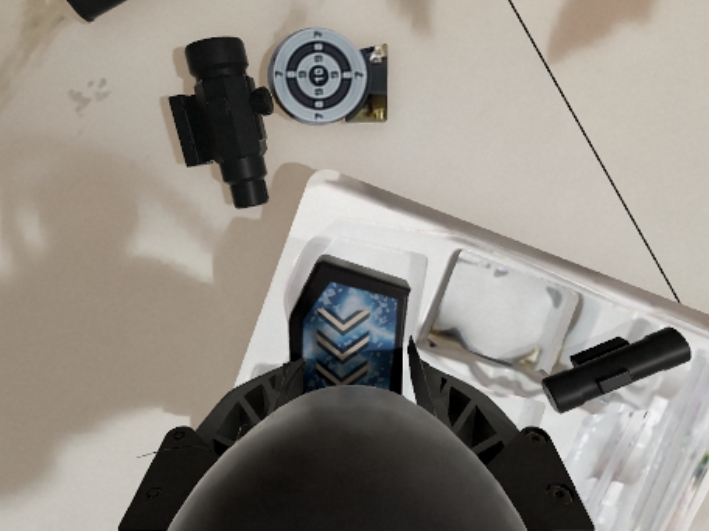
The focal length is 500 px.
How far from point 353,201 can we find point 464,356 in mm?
94

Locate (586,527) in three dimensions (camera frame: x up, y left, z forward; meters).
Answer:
(-0.055, -0.049, 0.105)

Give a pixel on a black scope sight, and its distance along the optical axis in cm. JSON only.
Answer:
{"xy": [234, 129], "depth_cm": 23.0}

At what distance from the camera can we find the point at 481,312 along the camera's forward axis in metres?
0.255

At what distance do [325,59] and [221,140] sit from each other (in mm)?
63

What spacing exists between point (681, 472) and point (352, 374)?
0.628 feet

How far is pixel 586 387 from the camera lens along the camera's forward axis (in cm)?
22.4

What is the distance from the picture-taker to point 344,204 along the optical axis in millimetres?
226

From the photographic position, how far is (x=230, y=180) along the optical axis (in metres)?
0.239

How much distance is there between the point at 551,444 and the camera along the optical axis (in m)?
0.127

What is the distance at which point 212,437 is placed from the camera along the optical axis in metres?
0.139

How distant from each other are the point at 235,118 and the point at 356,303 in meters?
0.110

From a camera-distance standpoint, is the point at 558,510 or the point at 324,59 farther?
the point at 324,59

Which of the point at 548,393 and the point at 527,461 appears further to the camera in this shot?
the point at 548,393

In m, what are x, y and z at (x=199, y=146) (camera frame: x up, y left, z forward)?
(0.057, 0.074, 0.242)

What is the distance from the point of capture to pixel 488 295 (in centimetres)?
25.4

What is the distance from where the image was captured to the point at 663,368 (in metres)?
0.223

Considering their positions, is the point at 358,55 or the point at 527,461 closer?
the point at 527,461
